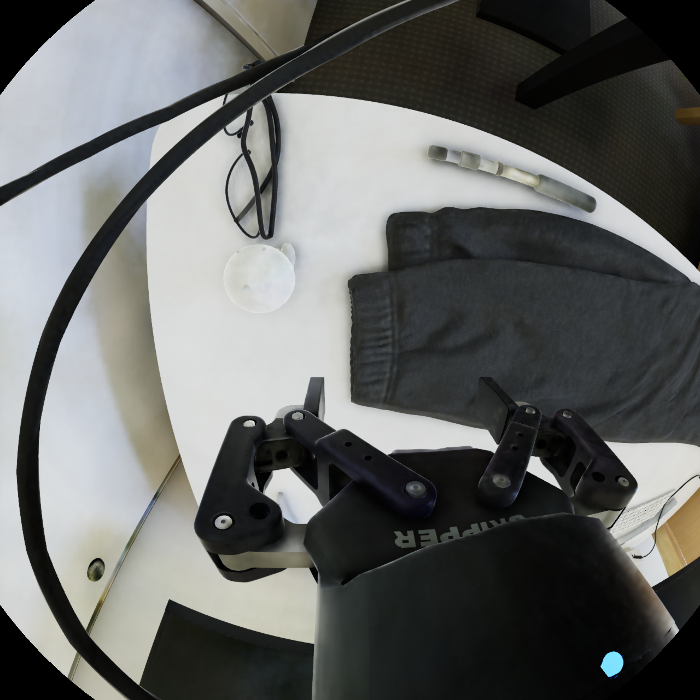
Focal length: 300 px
distance from the white keyboard seen at (646, 509) to the black glasses seen at (247, 219) is roughly 930 millimeters
distance from point (128, 534) to point (546, 219) is roughly 864 millimeters
distance from point (73, 449) to point (441, 106) is roughly 1226 millimeters
distance from point (342, 114) to point (273, 143) is roughly 54 millimeters
From the lens, the black glasses seen at (247, 219) is about 198 millimeters away.
